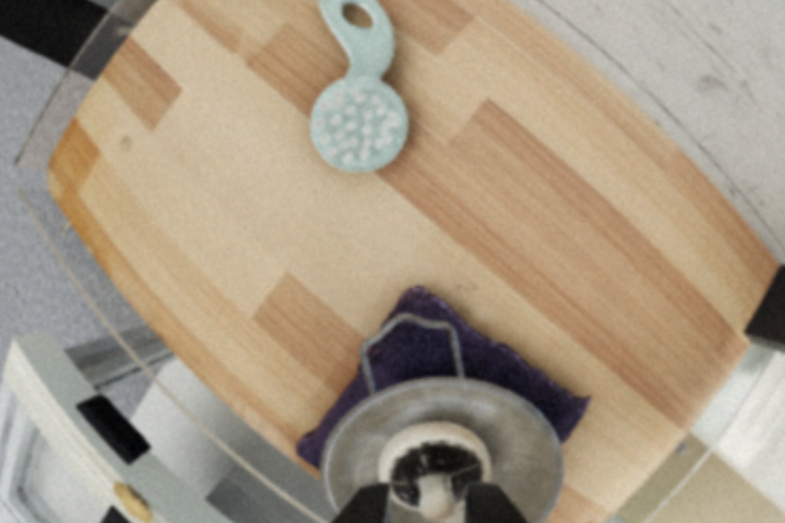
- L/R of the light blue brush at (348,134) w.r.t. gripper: left
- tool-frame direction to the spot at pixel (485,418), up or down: up
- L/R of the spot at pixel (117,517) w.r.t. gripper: left
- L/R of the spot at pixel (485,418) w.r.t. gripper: right
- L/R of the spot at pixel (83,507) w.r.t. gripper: left
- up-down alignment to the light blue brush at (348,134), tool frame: up: 14.7 cm
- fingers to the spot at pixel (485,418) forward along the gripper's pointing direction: 3.6 cm
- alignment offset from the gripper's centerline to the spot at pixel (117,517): left: 21.4 cm and down: 9.5 cm
